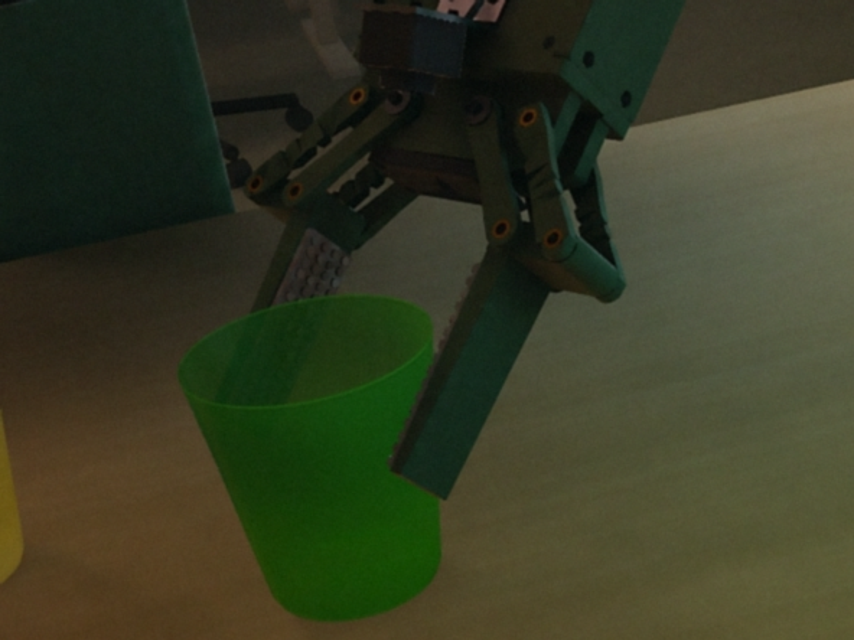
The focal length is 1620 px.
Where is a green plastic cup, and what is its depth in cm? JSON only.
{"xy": [341, 362], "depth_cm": 52.9}
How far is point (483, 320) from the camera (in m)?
0.476
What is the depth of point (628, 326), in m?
0.686
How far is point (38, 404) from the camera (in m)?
0.698
